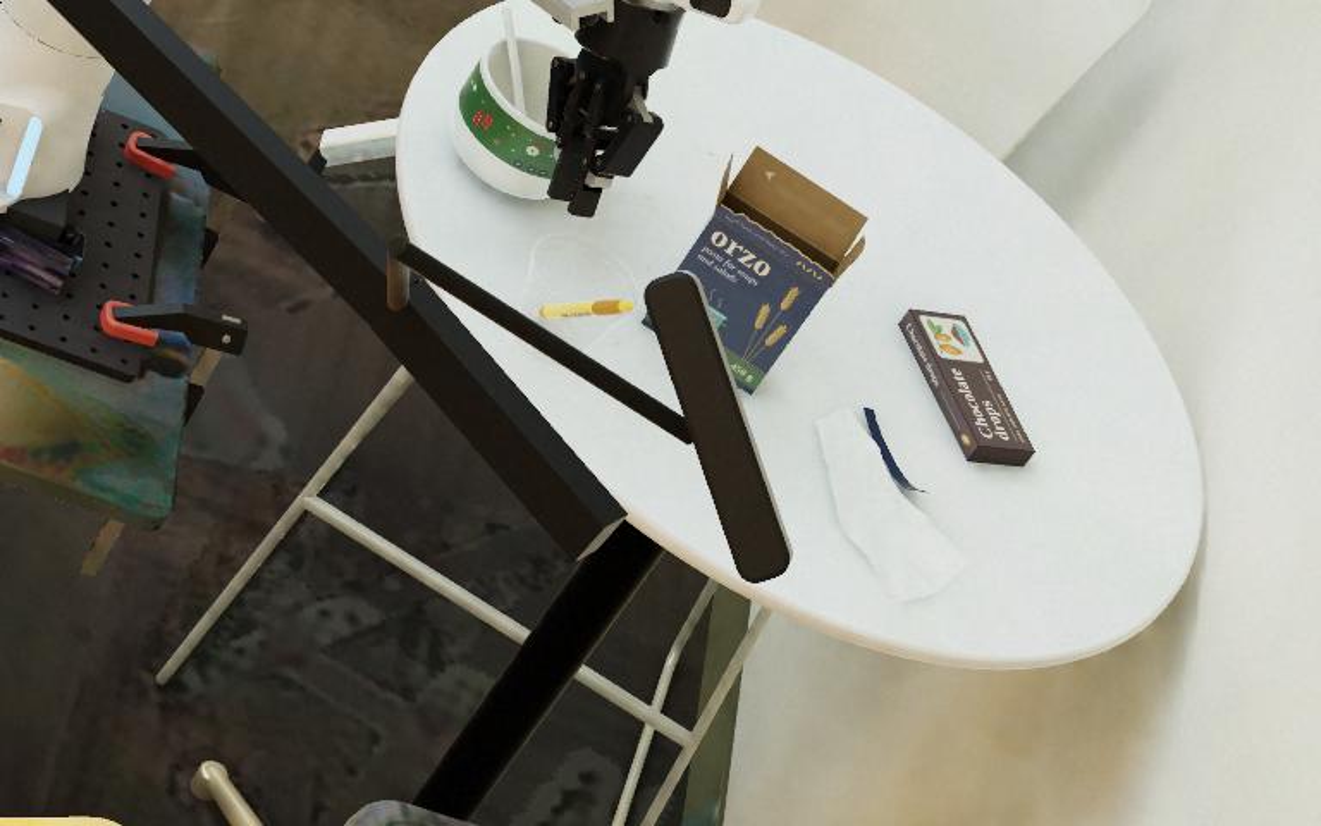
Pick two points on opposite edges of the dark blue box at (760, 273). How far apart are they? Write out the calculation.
True span ≈ 10.8 cm
Endpoints: (698, 232), (814, 309)
Span in the image = √((814 − 698)² + (309 − 232)²) = 139 px
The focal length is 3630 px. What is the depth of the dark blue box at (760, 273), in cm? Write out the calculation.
Depth = focal length × true span ÷ span in the image = 3630 × 10.8 ÷ 139 = 282.0 cm
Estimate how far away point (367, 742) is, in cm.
395.0
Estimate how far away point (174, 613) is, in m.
3.943
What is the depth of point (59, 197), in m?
2.823
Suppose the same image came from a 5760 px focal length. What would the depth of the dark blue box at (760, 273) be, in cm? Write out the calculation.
Depth = focal length × true span ÷ span in the image = 5760 × 10.8 ÷ 139 = 447.5 cm
